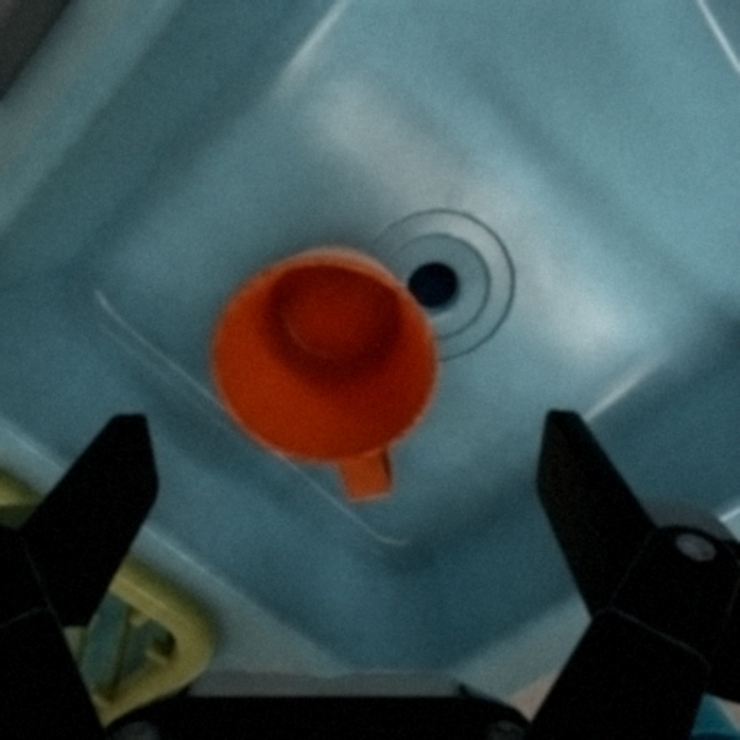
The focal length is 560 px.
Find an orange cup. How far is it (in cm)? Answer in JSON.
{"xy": [284, 353], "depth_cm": 17.7}
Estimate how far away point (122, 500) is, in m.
0.107
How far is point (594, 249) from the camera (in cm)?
16.9
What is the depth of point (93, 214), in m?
0.148
